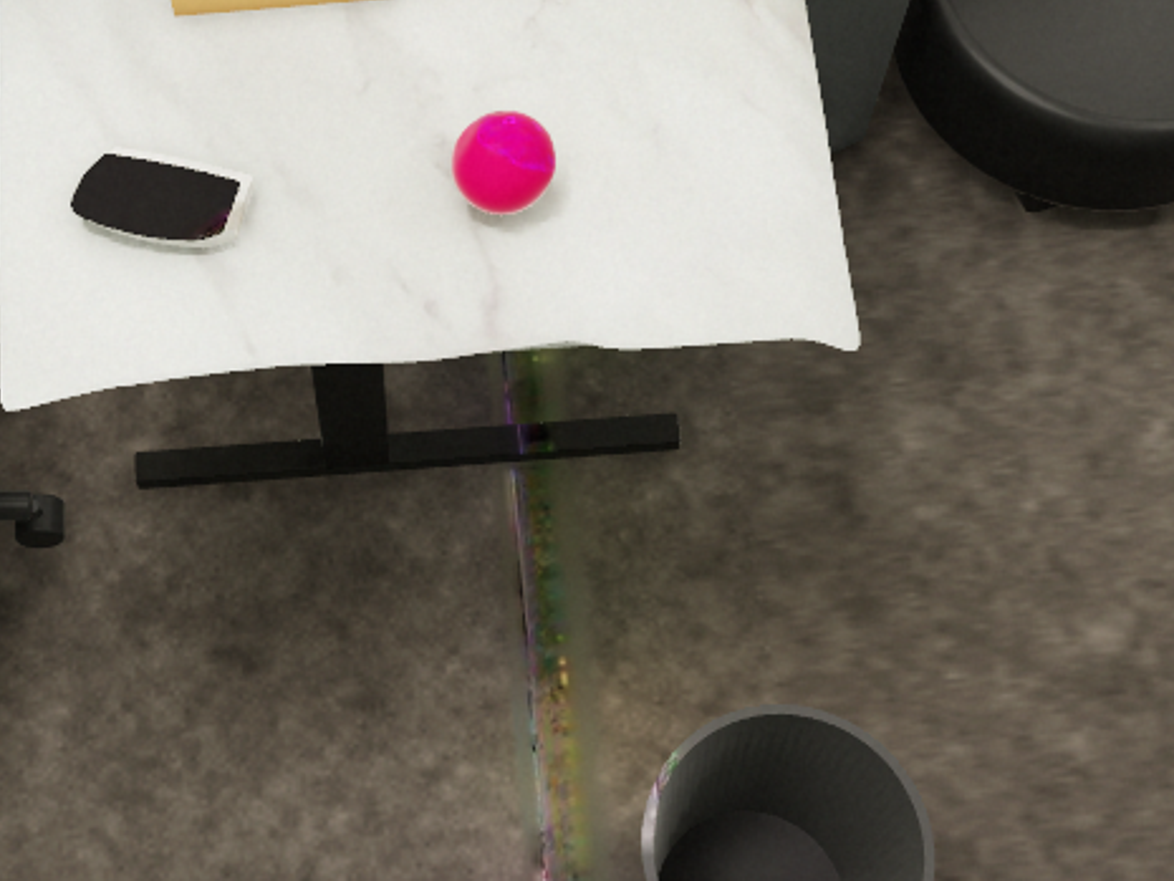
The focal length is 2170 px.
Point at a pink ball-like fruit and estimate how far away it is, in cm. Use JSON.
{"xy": [506, 160], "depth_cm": 155.2}
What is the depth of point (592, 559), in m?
2.242
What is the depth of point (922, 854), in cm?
185.0
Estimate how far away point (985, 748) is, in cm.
215.4
